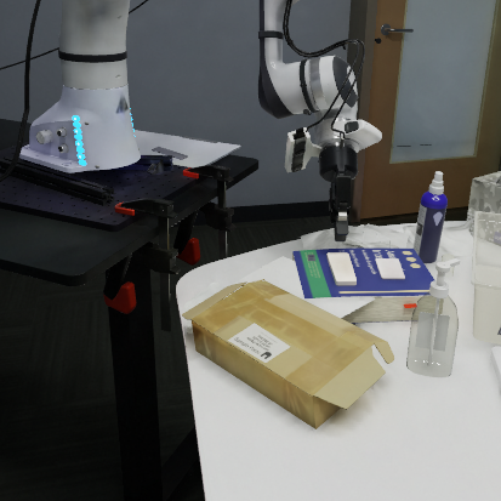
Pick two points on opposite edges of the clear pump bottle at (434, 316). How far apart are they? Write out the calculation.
Real size: about 6.3 cm
Endpoints: (412, 314), (458, 319)
Apparent size = sqrt((458 - 412)^2 + (319 - 314)^2) = 46 px
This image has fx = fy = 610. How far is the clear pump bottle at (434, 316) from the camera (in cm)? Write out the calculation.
Depth = focal length * real size / apparent size = 610 * 6.3 / 46 = 83.5 cm
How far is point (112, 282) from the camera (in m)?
1.071
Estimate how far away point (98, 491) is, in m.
1.563
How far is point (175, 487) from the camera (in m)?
1.477
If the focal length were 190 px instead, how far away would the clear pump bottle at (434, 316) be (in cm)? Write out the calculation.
Depth = focal length * real size / apparent size = 190 * 6.3 / 46 = 26.0 cm
